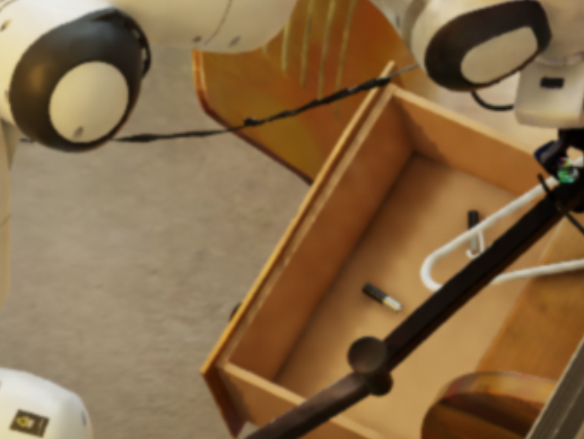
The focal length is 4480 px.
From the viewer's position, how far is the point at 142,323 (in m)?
5.010

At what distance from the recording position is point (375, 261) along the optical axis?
4.274m

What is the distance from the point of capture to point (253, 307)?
4147 mm

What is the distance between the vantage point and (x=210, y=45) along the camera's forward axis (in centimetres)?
362.2

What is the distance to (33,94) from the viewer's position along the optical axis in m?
3.494

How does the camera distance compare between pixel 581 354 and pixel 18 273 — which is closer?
pixel 581 354

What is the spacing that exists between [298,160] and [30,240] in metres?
0.812

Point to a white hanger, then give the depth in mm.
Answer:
(519,203), 4077 mm

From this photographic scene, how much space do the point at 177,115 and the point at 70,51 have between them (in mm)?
1624

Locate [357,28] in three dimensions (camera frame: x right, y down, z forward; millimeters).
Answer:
(66, -192, 4508)

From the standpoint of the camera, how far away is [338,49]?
4.465 m

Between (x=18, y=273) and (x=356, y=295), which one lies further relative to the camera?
(x=18, y=273)

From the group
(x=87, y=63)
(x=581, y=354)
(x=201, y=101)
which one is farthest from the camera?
(x=201, y=101)

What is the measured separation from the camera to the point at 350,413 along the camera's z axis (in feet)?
13.797

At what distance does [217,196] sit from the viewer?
5.060 m

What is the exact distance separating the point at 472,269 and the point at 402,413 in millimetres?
436

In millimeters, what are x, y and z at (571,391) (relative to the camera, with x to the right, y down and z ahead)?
(161, 99, 2586)

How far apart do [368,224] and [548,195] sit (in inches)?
22.29
